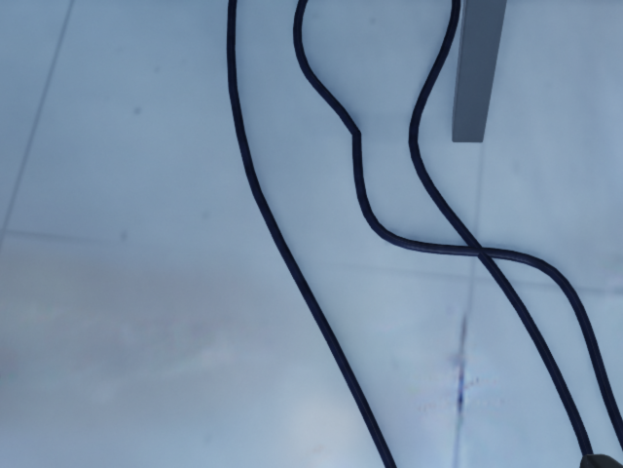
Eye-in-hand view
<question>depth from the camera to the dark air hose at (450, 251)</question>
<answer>107.2 cm</answer>
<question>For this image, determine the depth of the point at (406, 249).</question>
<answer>108.5 cm</answer>
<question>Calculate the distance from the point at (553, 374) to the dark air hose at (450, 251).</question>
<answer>18.9 cm</answer>
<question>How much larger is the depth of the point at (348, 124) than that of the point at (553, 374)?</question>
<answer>15.3 cm</answer>
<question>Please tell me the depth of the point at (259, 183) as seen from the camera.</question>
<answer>113.9 cm</answer>
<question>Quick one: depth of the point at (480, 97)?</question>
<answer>103.6 cm</answer>
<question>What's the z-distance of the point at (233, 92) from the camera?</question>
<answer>119.0 cm</answer>
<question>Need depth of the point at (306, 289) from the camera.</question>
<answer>106.9 cm</answer>
